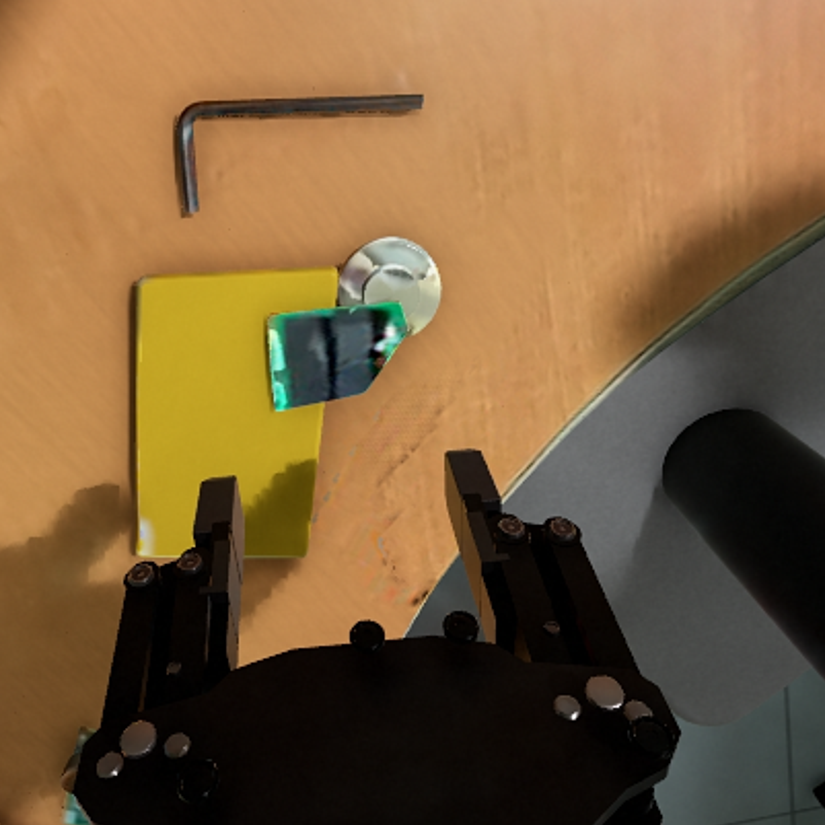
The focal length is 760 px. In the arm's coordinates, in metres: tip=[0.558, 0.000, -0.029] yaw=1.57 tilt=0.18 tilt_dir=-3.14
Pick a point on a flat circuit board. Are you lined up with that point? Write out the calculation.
Flat circuit board: pixel (367, 332)
Where the gripper would land: (331, 398)
Error right in the image ~ 0.013 m
Error up in the image ~ 0.021 m
Image right, in the arm's axes = (cos(yaw), sin(yaw)) = (cos(1.57), sin(1.57)) = (0.001, 1.000)
Image up, in the arm's axes = (-sin(yaw), cos(yaw)) = (-1.000, 0.001)
Move = error right * image right + error up * image up = 0.013 * (0.001, 1.000) + 0.021 * (-1.000, 0.001) = (-0.021, 0.013) m
Target = tip + move = (0.558, 0.000) + (-0.021, 0.013) = (0.537, 0.013) m
Length of the move = sqrt((-0.021)**2 + 0.013**2) = 0.025 m
Lined up (within 0.02 m)? 0.025 >= 0.02, so no
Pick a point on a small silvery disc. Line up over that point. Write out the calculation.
Small silvery disc: pixel (385, 274)
Where the gripper would land: (331, 398)
Error right in the image ~ 0.020 m
Error up in the image ~ 0.037 m
Image right, in the arm's axes = (cos(yaw), sin(yaw)) = (cos(1.57), sin(1.57)) = (0.001, 1.000)
Image up, in the arm's axes = (-sin(yaw), cos(yaw)) = (-1.000, 0.001)
Move = error right * image right + error up * image up = 0.020 * (0.001, 1.000) + 0.037 * (-1.000, 0.001) = (-0.037, 0.020) m
Target = tip + move = (0.558, 0.000) + (-0.037, 0.020) = (0.521, 0.020) m
Length of the move = sqrt((-0.037)**2 + 0.020**2) = 0.042 m
Lined up before moving (within 0.02 m)? 0.042 >= 0.02, so no
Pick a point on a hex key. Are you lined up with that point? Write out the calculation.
Hex key: pixel (229, 105)
Where the gripper would land: (331, 398)
Error right in the image ~ -0.019 m
Error up in the image ~ 0.090 m
Image right, in the arm's axes = (cos(yaw), sin(yaw)) = (cos(1.57), sin(1.57)) = (0.001, 1.000)
Image up, in the arm's axes = (-sin(yaw), cos(yaw)) = (-1.000, 0.001)
Move = error right * image right + error up * image up = -0.019 * (0.001, 1.000) + 0.090 * (-1.000, 0.001) = (-0.090, -0.019) m
Target = tip + move = (0.558, 0.000) + (-0.090, -0.019) = (0.468, -0.019) m
Length of the move = sqrt((-0.090)**2 + (-0.019)**2) = 0.092 m
Lined up (within 0.02 m)? 0.092 >= 0.02, so no
